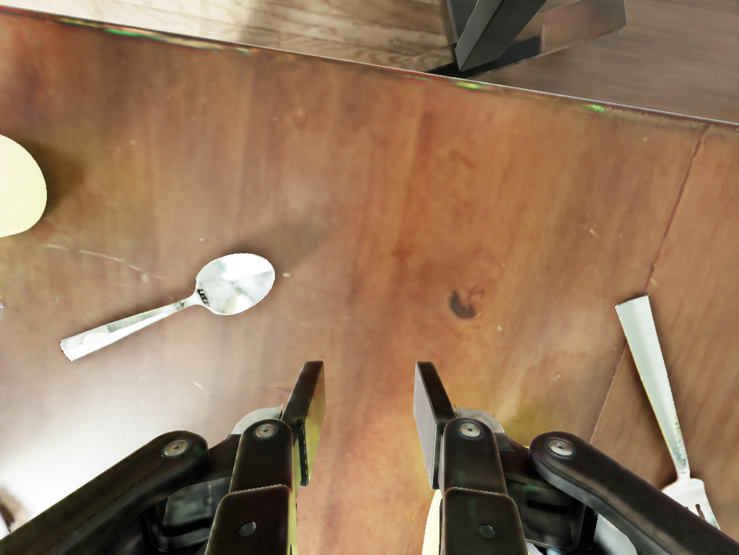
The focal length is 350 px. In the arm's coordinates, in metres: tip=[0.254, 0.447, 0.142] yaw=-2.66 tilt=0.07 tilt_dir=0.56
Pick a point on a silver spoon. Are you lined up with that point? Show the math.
Silver spoon: at (221, 291)
Going straight down, the gripper lands at: (377, 312)
Gap right in the image ≈ -0.096 m
Gap up in the image ≈ 0.012 m
Image right, in the arm's axes = (cos(yaw), sin(yaw)) = (cos(-2.66), sin(-2.66)) = (-0.886, -0.463)
Image up, in the arm's axes = (-sin(yaw), cos(yaw)) = (0.463, -0.886)
Move = gap right * image right + gap up * image up = -0.096 * (-0.886, -0.463) + 0.012 * (0.463, -0.886) = (0.091, 0.034) m
Target = tip + move = (0.254, 0.447) + (0.091, 0.034) = (0.345, 0.481) m
Distance to move = sqrt(0.091^2 + 0.034^2) = 0.097 m
Lined up (within 0.02 m)? 0.097 >= 0.02, so no
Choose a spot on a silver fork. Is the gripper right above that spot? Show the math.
Silver fork: at (641, 327)
Going straight down, the gripper lands at: (377, 312)
Gap right in the image ≈ 0.149 m
Gap up in the image ≈ -0.004 m
Image right, in the arm's axes = (cos(yaw), sin(yaw)) = (cos(-2.66), sin(-2.66)) = (-0.886, -0.463)
Image up, in the arm's axes = (-sin(yaw), cos(yaw)) = (0.463, -0.886)
Move = gap right * image right + gap up * image up = 0.149 * (-0.886, -0.463) + (-0.004) * (0.463, -0.886) = (-0.134, -0.065) m
Target = tip + move = (0.254, 0.447) + (-0.134, -0.065) = (0.120, 0.382) m
Distance to move = sqrt((-0.134)^2 + (-0.065)^2) = 0.149 m
Lined up (within 0.02 m)? 0.149 >= 0.02, so no
